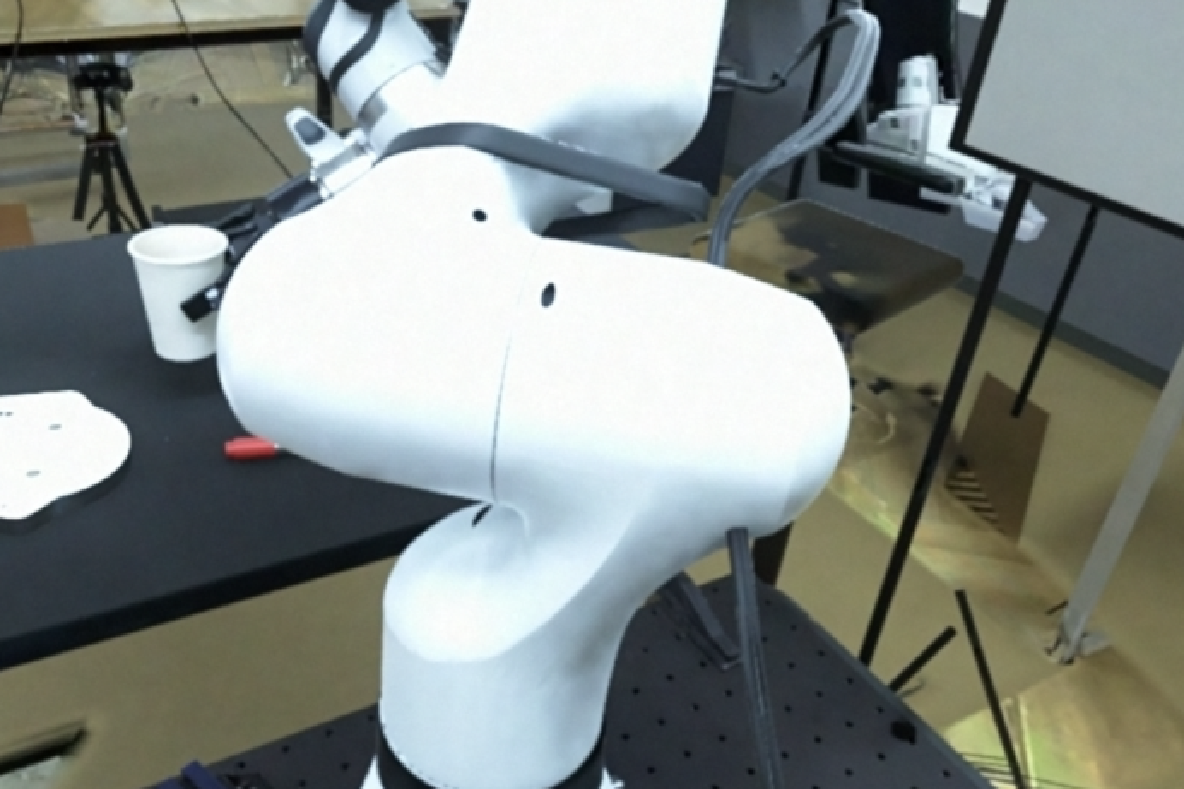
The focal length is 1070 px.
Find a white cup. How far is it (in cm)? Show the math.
Location: (156, 252)
Edge pixels: (177, 226), (177, 360)
Size in the image = 360 − 226 = 134 px
Real size ≈ 13.0 cm
Depth = focal length × real size ÷ size in the image = 1070 × 13.0 ÷ 134 = 103.8 cm
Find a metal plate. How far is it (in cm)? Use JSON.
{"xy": [72, 454], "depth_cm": 94.8}
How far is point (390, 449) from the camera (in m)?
0.41
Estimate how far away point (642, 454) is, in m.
0.38
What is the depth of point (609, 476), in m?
0.39
